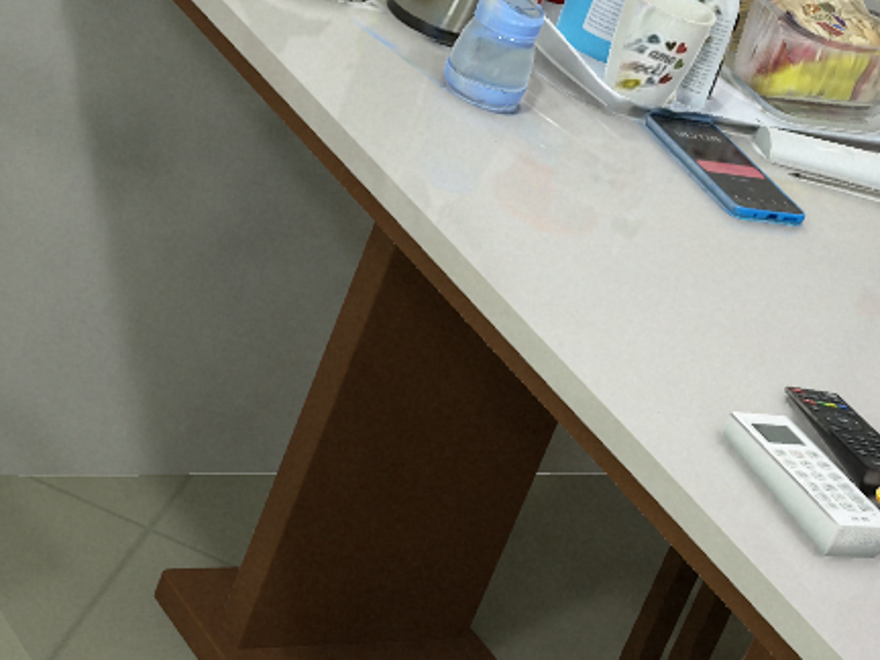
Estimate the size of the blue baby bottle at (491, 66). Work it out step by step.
Actual span: about 7.0 cm
Opposite edges: (452, 51), (527, 80)
Span in pixels = sqrt((527 - 452)^2 + (80 - 51)^2) = 80 px
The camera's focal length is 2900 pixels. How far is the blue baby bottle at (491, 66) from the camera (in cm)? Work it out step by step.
Distance = focal length * actual span / span in pixels = 2900 * 7.0 / 80 = 253.8 cm
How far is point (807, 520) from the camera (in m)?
2.013
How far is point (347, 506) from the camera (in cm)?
298.4
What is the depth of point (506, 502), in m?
3.115
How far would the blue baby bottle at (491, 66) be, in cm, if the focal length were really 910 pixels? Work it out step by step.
Distance = focal length * actual span / span in pixels = 910 * 7.0 / 80 = 79.6 cm
